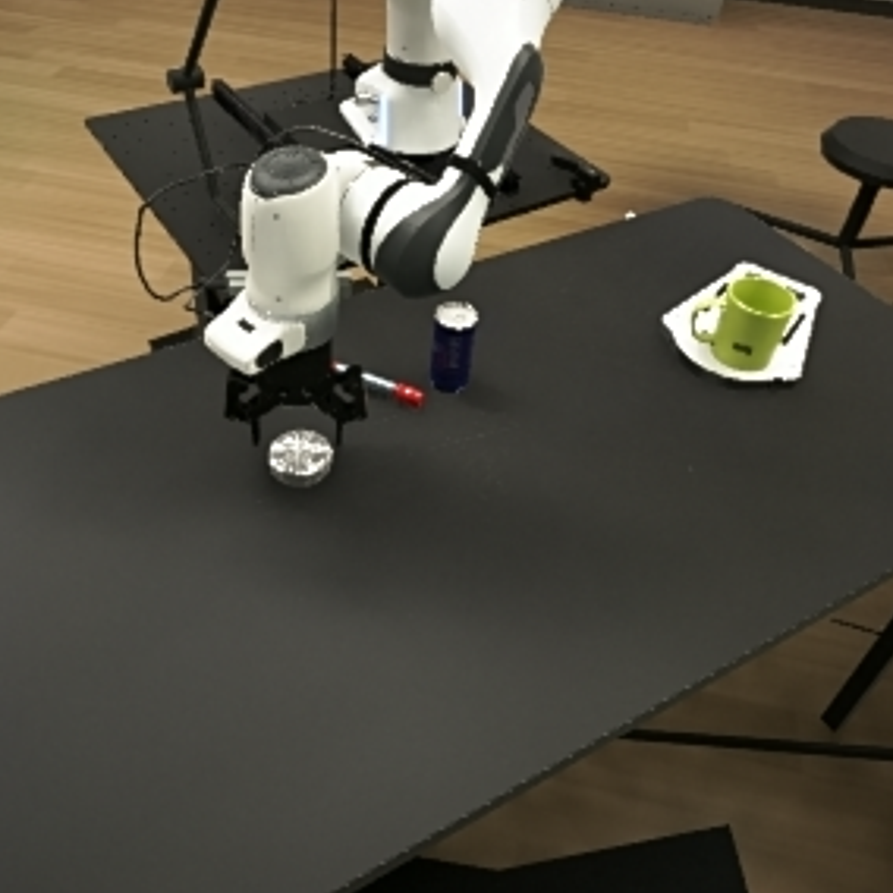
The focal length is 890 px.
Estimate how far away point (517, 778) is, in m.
0.757
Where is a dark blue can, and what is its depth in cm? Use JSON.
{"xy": [448, 369], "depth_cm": 110.1}
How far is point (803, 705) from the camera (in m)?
1.586
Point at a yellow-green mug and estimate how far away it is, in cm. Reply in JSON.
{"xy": [765, 325], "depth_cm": 110.2}
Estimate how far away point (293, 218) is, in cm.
75.6
